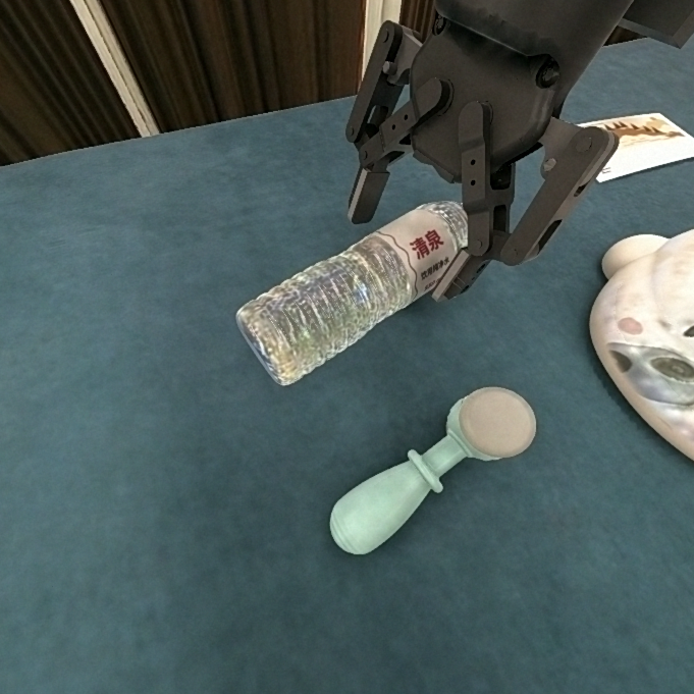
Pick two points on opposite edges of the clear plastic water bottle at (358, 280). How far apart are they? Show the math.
True span ≈ 5.5 cm
Opposite edges: (342, 252), (382, 319)
Span in pixels = √((382 - 342)² + (319 - 252)²) = 78 px
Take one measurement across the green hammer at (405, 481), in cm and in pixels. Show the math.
True span ≈ 12.2 cm
Opposite edges: (331, 530), (526, 402)
Span in pixels = √((526 - 331)² + (530 - 402)²) = 233 px
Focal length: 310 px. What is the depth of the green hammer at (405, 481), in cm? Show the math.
Distance = focal length × true span / span in pixels = 310 × 12.2 / 233 = 16.2 cm
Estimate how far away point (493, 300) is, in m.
0.265
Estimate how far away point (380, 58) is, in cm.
17.5
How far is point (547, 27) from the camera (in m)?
0.112
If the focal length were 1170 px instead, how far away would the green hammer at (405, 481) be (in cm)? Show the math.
Distance = focal length × true span / span in pixels = 1170 × 12.2 / 233 = 61.3 cm
